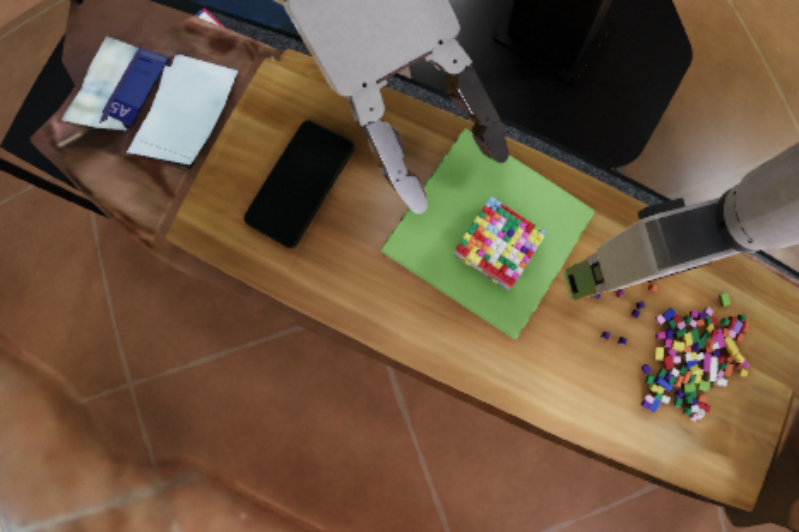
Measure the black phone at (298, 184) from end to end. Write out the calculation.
Physical size ~ 16.3 cm
Opposite edges: (267, 235), (331, 130)
Apparent size = sqrt((331 - 267)**2 + (235 - 130)**2) = 123 px
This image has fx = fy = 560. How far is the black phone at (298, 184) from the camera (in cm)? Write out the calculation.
Depth = focal length * physical size / apparent size = 560 * 16.3 / 123 = 74.2 cm
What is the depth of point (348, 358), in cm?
116.1
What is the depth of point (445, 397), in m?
1.140
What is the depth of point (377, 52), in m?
0.554
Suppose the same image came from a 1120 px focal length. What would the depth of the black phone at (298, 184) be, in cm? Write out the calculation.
Depth = focal length * physical size / apparent size = 1120 * 16.3 / 123 = 148.4 cm
